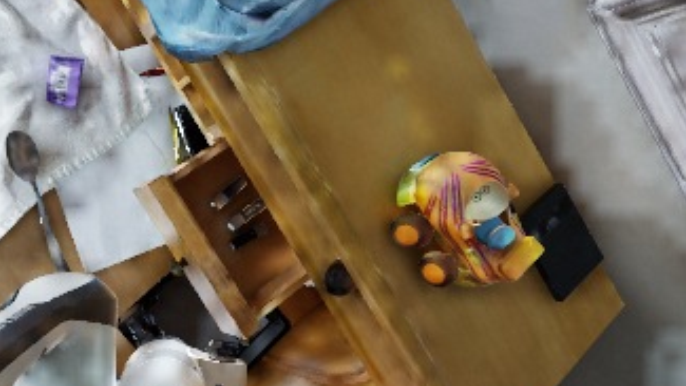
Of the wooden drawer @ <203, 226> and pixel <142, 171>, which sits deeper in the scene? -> pixel <142, 171>
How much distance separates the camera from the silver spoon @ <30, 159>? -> ~84.4 centimetres
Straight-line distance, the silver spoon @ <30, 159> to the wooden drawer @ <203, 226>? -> ~26.4 centimetres
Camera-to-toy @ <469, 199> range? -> ~58.6 centimetres
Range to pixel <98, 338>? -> ~58.5 centimetres
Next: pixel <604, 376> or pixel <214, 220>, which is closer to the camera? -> pixel <214, 220>
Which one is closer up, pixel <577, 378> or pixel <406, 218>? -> pixel <406, 218>
